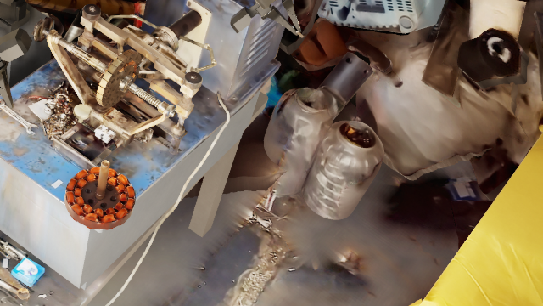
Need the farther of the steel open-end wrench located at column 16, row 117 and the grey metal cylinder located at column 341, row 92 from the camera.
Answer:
grey metal cylinder
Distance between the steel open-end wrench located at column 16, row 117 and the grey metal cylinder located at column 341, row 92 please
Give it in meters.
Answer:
1.21
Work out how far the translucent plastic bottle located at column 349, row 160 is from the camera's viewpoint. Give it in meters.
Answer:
2.90
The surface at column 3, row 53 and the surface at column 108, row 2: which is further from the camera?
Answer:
surface at column 108, row 2
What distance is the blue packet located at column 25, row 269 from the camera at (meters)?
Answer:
2.05
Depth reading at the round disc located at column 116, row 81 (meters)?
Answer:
1.88
